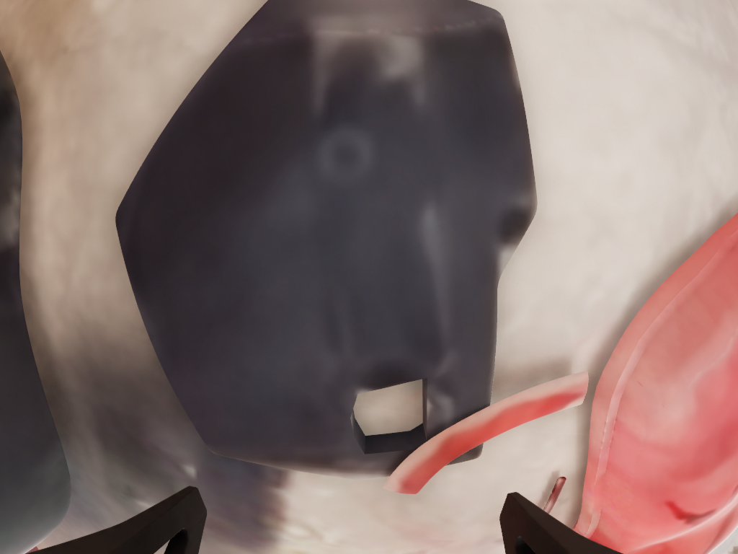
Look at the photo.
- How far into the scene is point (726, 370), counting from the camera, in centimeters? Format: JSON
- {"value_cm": 7.0}
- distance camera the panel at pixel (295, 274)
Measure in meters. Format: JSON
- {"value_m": 0.083}
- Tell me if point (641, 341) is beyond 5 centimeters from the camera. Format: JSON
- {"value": true}
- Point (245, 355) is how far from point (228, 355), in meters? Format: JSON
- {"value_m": 0.005}
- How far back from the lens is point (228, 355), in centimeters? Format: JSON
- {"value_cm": 8.9}
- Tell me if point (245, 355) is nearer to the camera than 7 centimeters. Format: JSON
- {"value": false}
